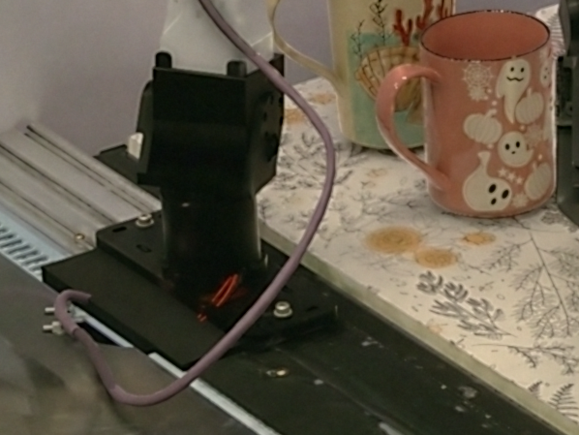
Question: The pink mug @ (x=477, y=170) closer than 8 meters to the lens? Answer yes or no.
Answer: Yes.

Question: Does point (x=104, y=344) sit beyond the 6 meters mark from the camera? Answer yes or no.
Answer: No.

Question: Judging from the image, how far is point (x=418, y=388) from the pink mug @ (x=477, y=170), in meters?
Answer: 0.24 meters.

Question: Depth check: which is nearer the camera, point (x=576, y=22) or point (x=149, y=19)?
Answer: Point (x=576, y=22).

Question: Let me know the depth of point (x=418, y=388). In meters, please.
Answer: 3.00 meters.

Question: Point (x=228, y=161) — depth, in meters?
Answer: 3.09 meters.

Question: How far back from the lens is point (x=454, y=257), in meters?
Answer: 3.16 meters.

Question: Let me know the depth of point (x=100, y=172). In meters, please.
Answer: 3.31 meters.

